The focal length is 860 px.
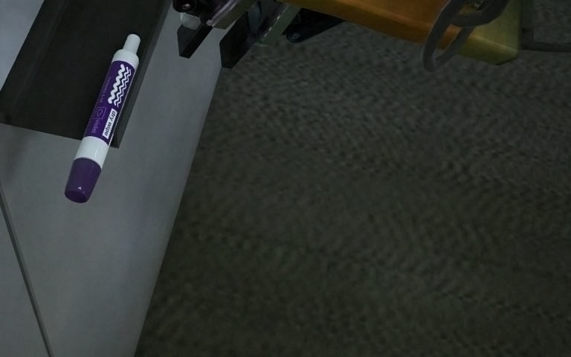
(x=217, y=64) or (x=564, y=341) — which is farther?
(x=217, y=64)

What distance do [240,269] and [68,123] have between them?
974 millimetres

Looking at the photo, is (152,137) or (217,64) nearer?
(152,137)

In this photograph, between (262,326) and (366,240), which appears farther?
(366,240)

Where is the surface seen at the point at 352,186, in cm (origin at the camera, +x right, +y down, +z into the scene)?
(12.6, 1.5, 164.3)

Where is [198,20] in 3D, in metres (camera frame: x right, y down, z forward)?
(-0.053, -0.096, 0.526)

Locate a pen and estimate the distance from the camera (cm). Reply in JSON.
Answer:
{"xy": [105, 111], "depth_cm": 55.4}

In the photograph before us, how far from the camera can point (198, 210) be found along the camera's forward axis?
157.7cm

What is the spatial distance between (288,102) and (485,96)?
417mm

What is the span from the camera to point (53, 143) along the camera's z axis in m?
0.70

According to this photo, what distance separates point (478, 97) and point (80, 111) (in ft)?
4.41

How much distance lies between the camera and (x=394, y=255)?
5.154 feet

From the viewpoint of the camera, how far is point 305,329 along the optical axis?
1473 millimetres

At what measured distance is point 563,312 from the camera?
5.068 ft

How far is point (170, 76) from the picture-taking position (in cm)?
118.7

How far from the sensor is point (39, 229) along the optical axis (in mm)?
713

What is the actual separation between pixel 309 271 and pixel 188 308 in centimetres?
22.4

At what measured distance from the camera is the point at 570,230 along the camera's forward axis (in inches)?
64.67
